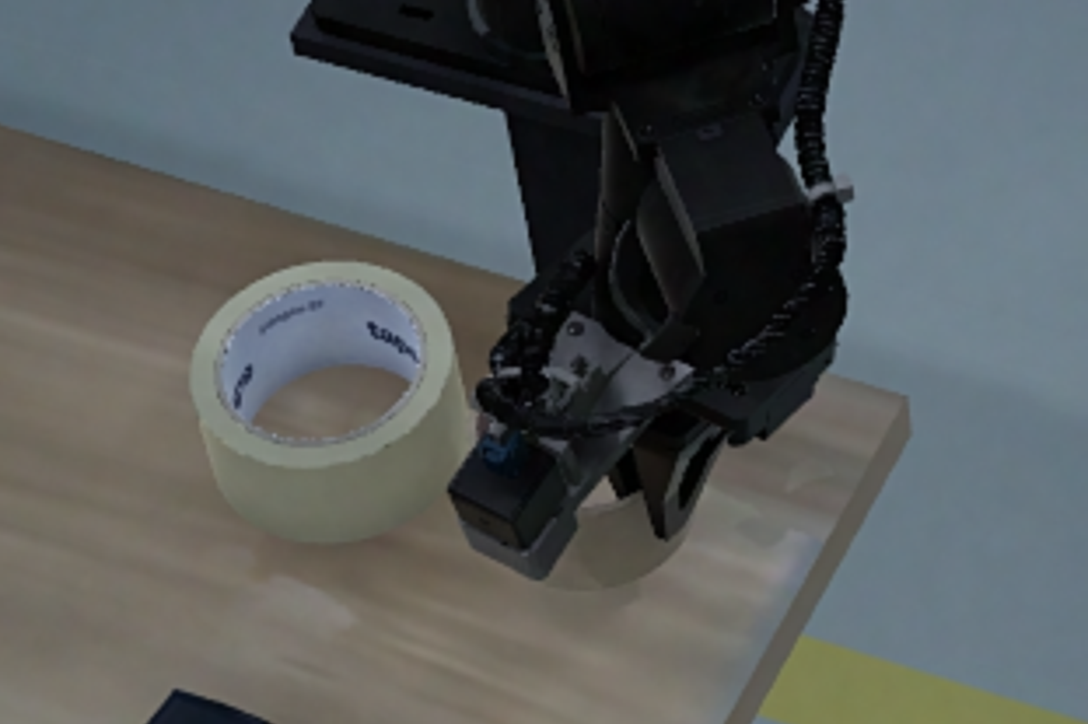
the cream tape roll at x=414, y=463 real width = 10 cm
